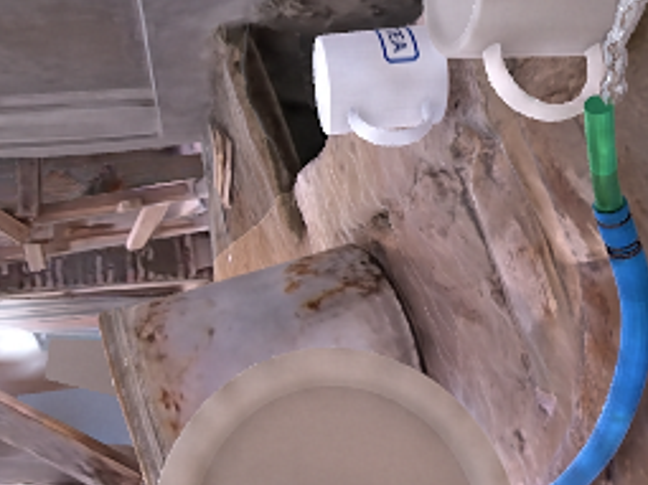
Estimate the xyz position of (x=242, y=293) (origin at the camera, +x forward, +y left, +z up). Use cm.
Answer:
(97.0, 10.6, -6.6)

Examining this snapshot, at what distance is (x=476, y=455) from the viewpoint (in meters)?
0.17

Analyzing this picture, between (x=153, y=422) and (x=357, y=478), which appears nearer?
(x=357, y=478)

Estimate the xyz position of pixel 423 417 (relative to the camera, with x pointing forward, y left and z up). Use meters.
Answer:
(0.177, -0.023, -0.040)

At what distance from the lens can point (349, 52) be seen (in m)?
0.60

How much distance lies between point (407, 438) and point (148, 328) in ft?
2.58

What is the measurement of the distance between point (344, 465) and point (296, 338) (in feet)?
2.50

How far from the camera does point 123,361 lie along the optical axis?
87.9cm

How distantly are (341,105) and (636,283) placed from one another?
0.27 meters

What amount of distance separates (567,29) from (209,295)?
2.169 feet

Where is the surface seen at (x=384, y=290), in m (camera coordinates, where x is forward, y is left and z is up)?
(0.978, -0.078, -0.062)

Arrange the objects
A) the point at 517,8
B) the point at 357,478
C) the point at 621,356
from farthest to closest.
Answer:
1. the point at 621,356
2. the point at 517,8
3. the point at 357,478

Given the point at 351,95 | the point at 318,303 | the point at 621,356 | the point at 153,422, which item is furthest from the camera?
the point at 318,303

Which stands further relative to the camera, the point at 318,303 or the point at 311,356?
the point at 318,303

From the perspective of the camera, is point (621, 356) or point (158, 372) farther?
point (158, 372)

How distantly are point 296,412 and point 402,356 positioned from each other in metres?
0.80

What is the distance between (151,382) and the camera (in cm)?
87.3

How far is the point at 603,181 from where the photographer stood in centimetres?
39.3

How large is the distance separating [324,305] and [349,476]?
2.576 feet

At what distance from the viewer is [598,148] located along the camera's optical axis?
37.4 cm

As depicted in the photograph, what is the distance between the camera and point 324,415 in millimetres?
174

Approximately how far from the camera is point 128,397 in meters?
0.86

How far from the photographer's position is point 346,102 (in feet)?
1.96
